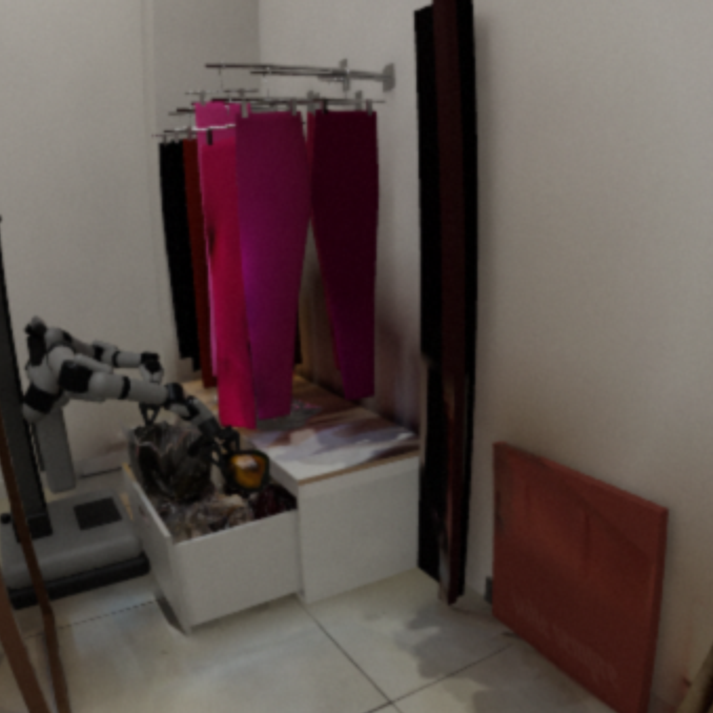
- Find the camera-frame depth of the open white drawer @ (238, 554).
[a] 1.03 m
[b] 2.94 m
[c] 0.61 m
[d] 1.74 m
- d
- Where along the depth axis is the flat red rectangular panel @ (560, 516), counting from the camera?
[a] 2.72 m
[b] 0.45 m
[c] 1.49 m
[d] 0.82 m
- c
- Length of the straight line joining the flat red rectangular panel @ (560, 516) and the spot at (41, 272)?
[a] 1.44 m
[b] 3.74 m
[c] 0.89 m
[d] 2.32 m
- d
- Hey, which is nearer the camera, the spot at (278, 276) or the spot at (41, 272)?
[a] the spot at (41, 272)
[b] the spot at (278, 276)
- b
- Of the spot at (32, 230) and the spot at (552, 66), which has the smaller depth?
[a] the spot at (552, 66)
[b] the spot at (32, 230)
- a
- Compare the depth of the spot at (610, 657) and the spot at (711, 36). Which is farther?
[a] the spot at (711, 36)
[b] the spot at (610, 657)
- b
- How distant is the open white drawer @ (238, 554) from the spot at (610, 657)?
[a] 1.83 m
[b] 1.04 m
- b
